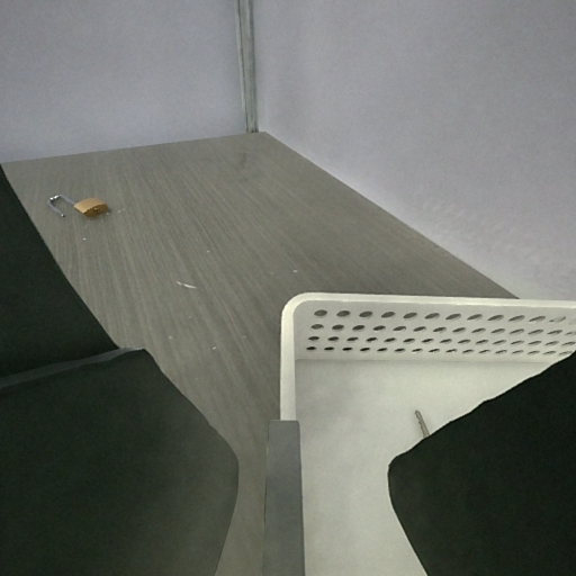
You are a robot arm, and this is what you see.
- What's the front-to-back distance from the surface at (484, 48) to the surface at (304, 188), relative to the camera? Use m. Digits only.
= 0.162
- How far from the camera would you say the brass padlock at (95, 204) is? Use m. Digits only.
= 0.290
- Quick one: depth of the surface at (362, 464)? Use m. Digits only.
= 0.144
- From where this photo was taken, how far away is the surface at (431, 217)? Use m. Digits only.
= 0.330
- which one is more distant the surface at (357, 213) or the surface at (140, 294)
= surface at (357, 213)
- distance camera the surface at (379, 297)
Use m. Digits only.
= 0.130
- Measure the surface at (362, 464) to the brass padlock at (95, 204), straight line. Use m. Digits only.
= 0.419
